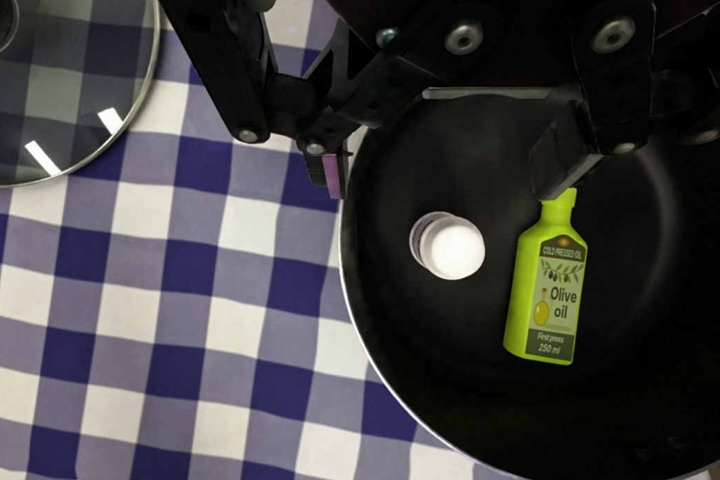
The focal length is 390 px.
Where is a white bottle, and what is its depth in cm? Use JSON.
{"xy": [459, 259], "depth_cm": 22.4}
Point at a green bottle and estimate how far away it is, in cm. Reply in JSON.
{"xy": [535, 316], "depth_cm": 26.1}
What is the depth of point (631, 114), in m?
0.09
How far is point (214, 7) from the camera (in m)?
0.07
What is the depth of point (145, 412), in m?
0.31
